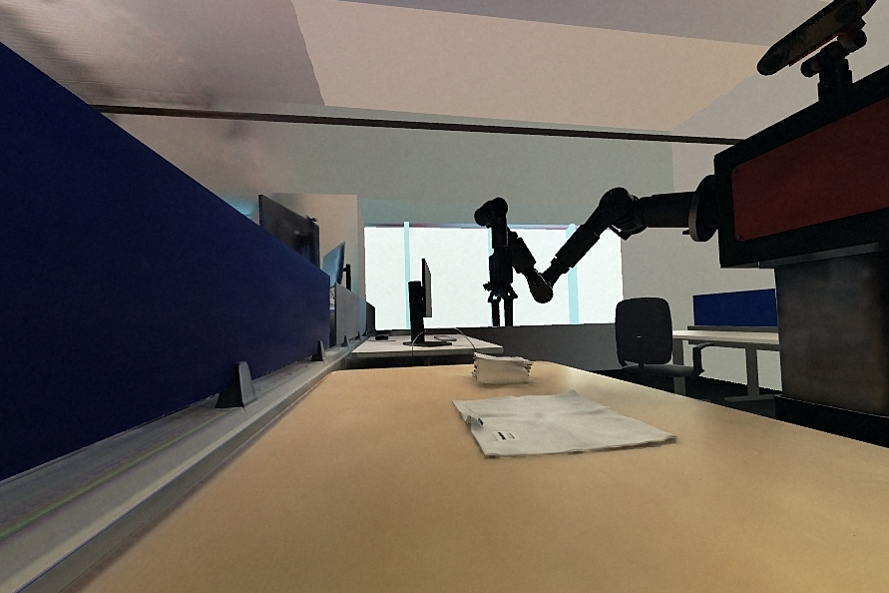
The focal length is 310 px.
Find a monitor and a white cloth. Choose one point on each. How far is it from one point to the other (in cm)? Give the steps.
Monitor: at (419, 303), depth ≈ 181.7 cm
White cloth: at (487, 368), depth ≈ 89.0 cm
Offset in the image plane ≈ 31.5 cm
Depth offset = 181.7 - 89.0 = 92.7 cm
Straight-line distance = sqrt(offset in the image plane^2 + depth offset^2) = sqrt(31.5^2 + 92.7^2) = 97.9 cm
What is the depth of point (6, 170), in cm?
21.8
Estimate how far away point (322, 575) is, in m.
0.24
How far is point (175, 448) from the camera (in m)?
0.35
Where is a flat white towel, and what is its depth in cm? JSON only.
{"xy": [490, 417], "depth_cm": 58.6}
